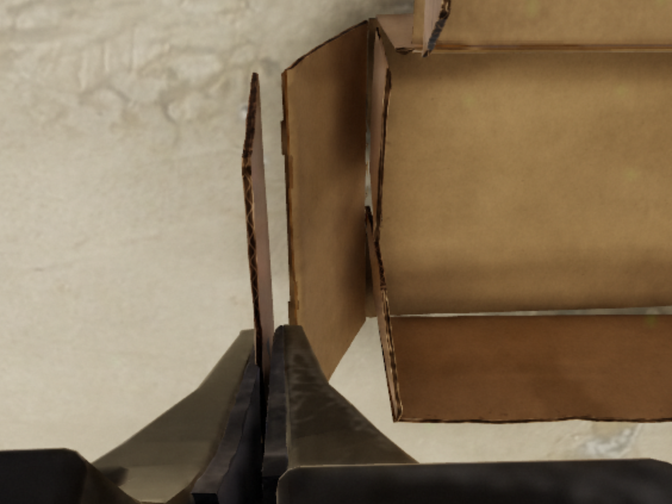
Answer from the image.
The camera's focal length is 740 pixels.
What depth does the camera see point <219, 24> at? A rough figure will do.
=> 19 centimetres
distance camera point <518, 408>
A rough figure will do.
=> 19 centimetres
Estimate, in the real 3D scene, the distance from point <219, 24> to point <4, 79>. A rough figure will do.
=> 6 centimetres
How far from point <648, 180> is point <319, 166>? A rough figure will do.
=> 10 centimetres
